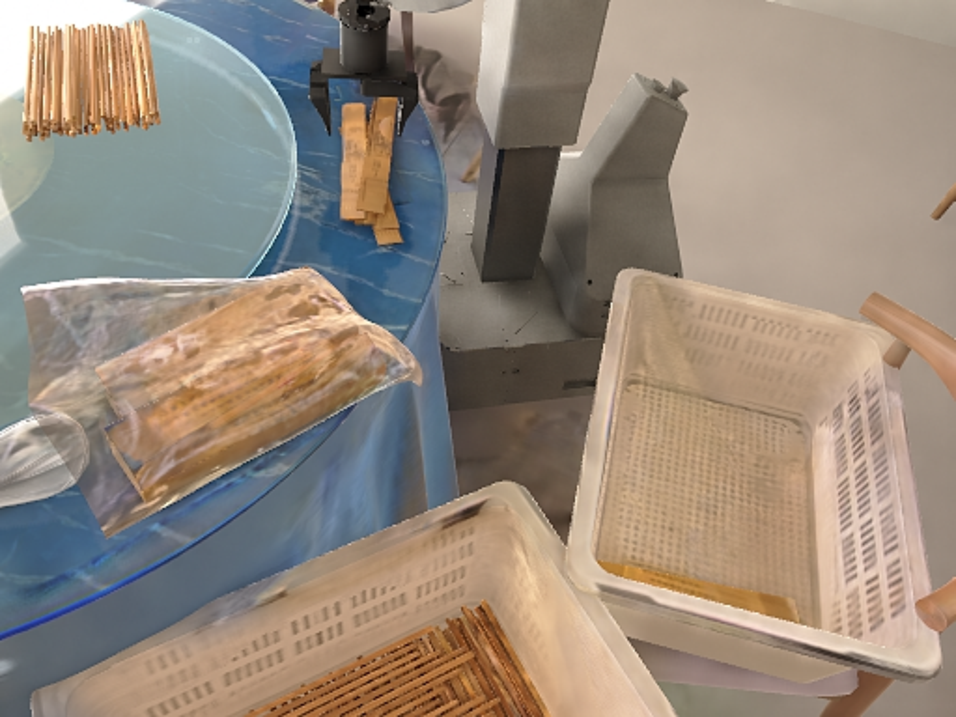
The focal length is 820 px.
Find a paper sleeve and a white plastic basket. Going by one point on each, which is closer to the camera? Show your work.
Paper sleeve: at (372, 193), depth ≈ 106.3 cm
White plastic basket: at (717, 492), depth ≈ 120.7 cm
Compare the depths: 106.3 < 120.7
Closer to the camera: paper sleeve
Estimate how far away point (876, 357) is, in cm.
116.5
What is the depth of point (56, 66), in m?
1.108
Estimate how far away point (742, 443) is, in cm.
127.2
